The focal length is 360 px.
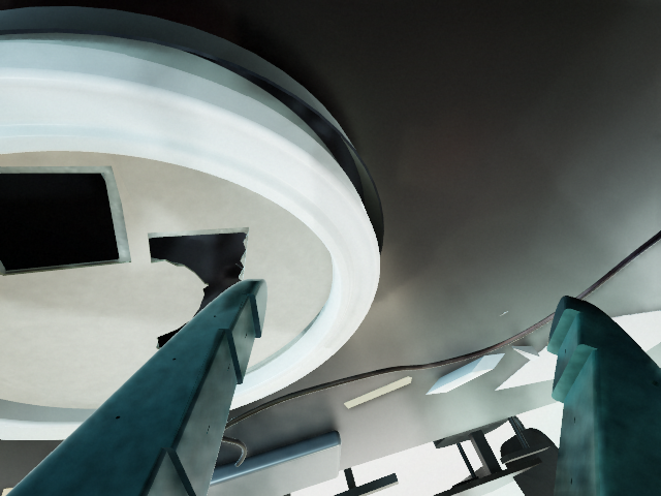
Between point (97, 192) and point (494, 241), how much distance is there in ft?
0.62

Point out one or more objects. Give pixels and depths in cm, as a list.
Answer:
- small white slab [440,385]: 34.3 cm

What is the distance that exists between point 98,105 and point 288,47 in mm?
54

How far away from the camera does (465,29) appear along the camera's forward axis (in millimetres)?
113

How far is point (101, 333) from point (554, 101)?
19.5 cm

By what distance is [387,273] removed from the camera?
19.9 cm

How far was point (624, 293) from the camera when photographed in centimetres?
33.0

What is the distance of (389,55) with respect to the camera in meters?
0.11

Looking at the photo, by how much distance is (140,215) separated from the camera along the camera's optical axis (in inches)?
4.15

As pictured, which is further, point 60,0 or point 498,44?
point 498,44

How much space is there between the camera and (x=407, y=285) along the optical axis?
21.4cm

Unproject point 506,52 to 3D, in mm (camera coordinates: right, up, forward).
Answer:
(59, 66, 122)

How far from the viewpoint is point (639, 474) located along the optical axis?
3.9cm

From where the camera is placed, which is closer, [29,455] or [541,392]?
[29,455]

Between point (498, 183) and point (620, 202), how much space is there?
3.95 inches

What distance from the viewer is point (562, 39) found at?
12.4 cm

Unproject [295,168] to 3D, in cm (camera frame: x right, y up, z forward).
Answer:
(-0.9, 2.0, 9.3)

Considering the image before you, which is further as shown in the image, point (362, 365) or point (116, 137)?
point (362, 365)
